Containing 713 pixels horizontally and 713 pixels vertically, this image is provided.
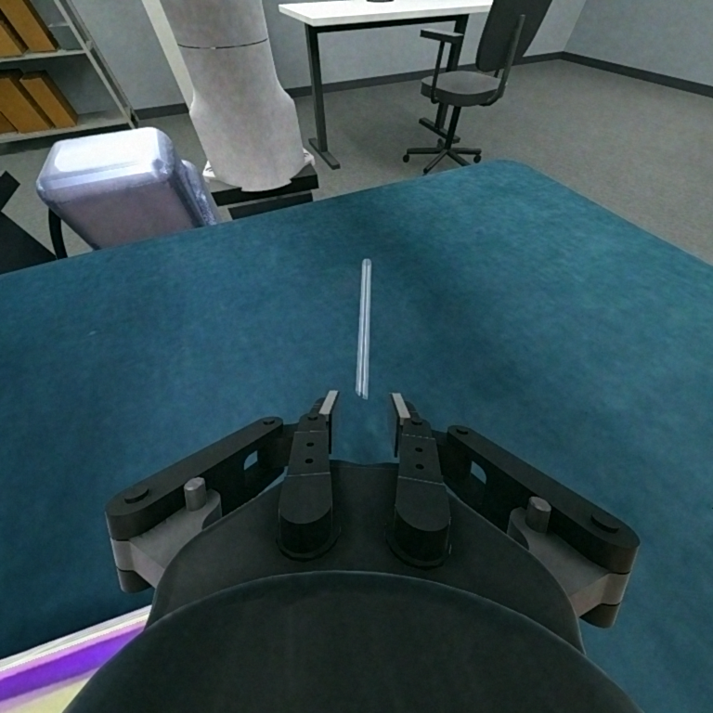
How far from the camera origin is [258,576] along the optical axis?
48mm

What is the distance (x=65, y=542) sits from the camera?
0.554 feet

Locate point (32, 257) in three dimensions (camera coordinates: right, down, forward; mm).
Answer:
(-578, -177, 434)

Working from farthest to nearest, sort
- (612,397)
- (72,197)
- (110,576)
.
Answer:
(72,197)
(612,397)
(110,576)

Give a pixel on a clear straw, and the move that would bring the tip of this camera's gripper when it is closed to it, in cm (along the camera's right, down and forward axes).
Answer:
[364,324], offset (0.3, -6.7, 10.1)

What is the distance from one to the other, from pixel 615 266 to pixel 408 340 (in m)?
0.299

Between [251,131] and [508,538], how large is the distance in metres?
0.485

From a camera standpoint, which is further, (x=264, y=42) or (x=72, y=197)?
(x=72, y=197)

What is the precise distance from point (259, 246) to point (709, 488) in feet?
1.632

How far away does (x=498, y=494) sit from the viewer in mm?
82

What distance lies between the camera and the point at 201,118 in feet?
1.093

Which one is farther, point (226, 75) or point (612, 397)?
point (226, 75)

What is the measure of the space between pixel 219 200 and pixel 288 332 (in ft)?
0.967

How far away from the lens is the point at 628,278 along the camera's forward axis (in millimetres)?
298

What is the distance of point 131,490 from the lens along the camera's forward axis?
0.211 ft

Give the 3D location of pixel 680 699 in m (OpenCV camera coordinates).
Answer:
(0.176, 0.186, 0.132)

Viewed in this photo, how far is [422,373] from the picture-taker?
0.768 ft

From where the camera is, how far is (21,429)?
209 mm
